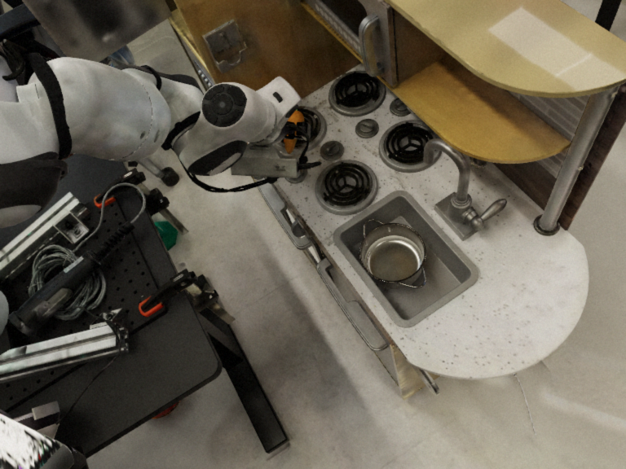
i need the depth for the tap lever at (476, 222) Approx. 92 cm
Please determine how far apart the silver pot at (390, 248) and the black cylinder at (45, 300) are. Approx. 65 cm
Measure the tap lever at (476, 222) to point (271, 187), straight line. Approx. 54 cm
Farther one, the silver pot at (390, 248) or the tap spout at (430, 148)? The silver pot
